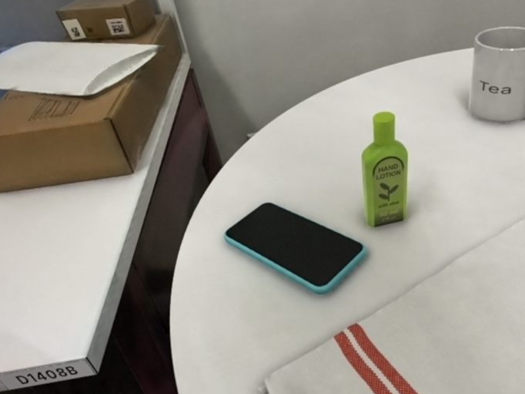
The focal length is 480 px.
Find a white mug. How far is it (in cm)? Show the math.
Pixel: (512, 76)
Edges: (515, 120), (523, 27)
Size in pixels = √((523 − 515)² + (120 − 27)²) = 93 px
Physical size ≈ 11.9 cm
Depth = focal length × physical size ÷ size in pixels = 480 × 11.9 ÷ 93 = 61.4 cm
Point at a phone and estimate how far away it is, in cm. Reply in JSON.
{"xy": [318, 270], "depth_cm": 43.4}
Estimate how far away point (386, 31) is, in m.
1.036
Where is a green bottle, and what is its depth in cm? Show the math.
Pixel: (386, 161)
Edges: (362, 184), (407, 182)
Size in pixels = √((407 − 362)² + (184 − 182)²) = 45 px
Physical size ≈ 4.3 cm
Depth = focal length × physical size ÷ size in pixels = 480 × 4.3 ÷ 45 = 45.9 cm
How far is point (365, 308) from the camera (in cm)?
40.8
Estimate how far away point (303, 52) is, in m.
1.044
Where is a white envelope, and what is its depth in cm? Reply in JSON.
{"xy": [85, 71], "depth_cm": 64.3}
